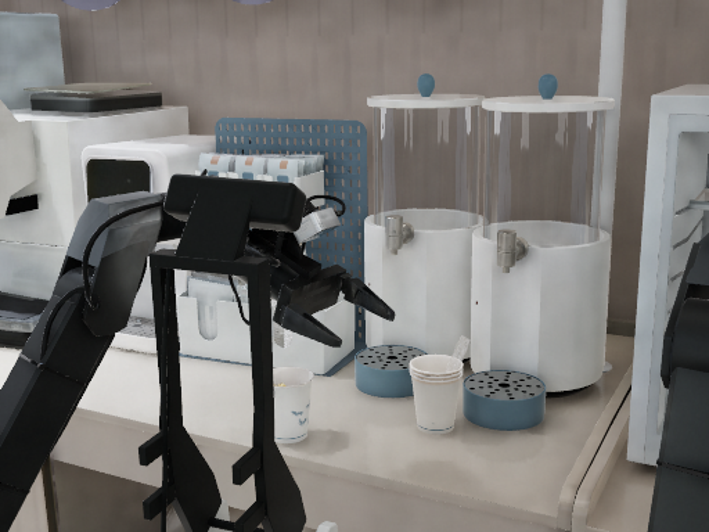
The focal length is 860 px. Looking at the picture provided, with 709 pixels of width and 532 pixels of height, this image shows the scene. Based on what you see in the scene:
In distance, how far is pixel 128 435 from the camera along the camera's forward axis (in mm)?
1273

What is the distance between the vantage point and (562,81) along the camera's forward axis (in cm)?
153.1

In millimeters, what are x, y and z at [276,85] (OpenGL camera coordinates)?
(-164, 378, -1801)

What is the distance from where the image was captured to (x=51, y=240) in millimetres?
1598

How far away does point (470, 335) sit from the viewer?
4.608ft

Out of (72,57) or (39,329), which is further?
(72,57)

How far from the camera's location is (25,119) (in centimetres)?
155.7

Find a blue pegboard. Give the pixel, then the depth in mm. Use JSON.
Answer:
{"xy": [349, 229], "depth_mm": 1497}

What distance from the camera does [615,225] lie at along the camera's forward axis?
154.5cm

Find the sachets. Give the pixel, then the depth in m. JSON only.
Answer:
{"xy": [280, 166], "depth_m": 1.414}

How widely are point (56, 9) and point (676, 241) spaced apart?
1.597 meters

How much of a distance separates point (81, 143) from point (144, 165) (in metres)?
0.183

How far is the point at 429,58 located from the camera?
64.36 inches

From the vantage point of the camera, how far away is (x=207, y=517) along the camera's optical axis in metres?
0.726

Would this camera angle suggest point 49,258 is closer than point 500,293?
No

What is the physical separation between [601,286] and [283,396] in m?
0.498

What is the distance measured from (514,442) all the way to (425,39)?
2.704ft

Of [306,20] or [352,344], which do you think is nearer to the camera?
[352,344]

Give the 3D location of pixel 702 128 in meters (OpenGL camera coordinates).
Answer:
(0.381, 0.151, -0.940)
